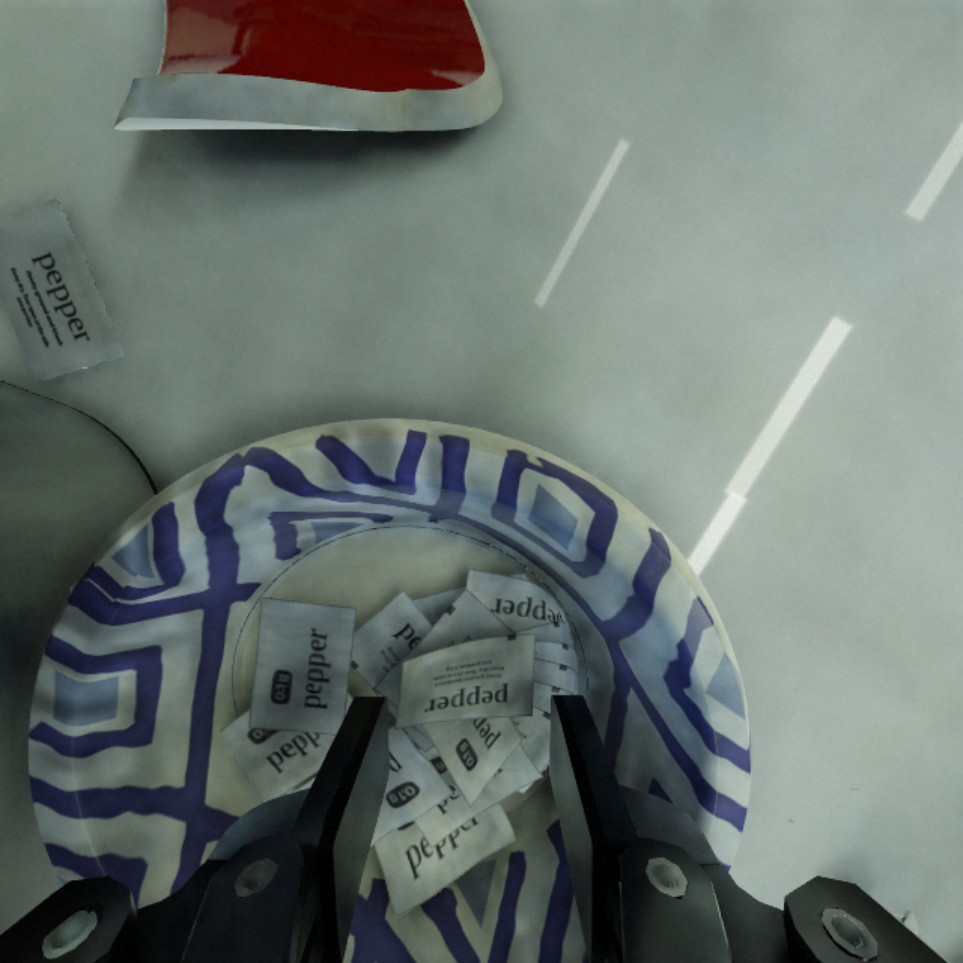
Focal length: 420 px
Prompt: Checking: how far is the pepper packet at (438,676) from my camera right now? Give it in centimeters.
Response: Around 10.6 cm.

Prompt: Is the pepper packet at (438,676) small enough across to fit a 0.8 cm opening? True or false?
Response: False.

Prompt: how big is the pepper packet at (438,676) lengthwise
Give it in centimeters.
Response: Around 3.4 cm.

